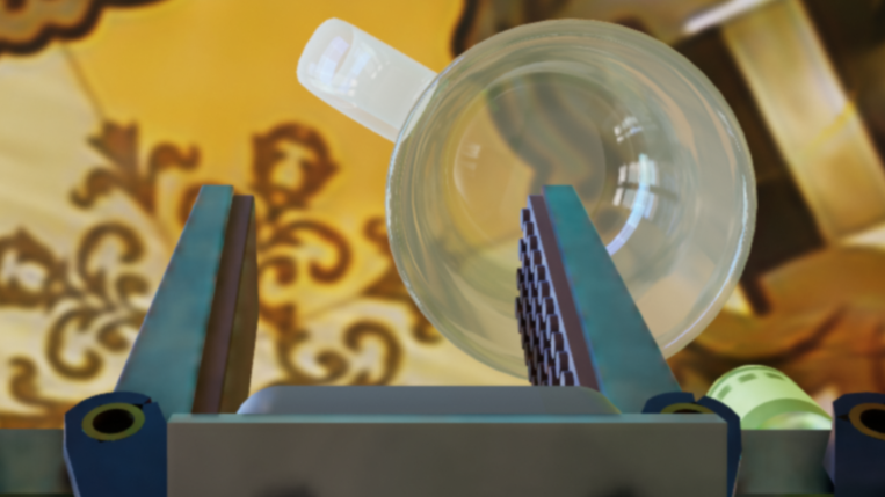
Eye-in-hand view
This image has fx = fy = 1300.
Input: Estimate the vertical offset, in the tool frame, from the end-effector axis to the spot at [767, 418]. Report lengths in meters. No need to be exact. Answer in JSON. Count down as positive.
Output: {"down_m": 0.09}
Input: Sideways and up-down adjustment to point the claw at the spot at [751, 370]? Report lengths in meters. No need to be exact. Answer in JSON. Use signs: + is right and down.
Output: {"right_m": 0.10, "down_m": 0.11}
Input: how far left or right do the fingers have to go to be in line with the spot at [767, 418]
Report lengths in meters. No need to be exact. Answer in JSON. Count right as positive.
Output: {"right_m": 0.09}
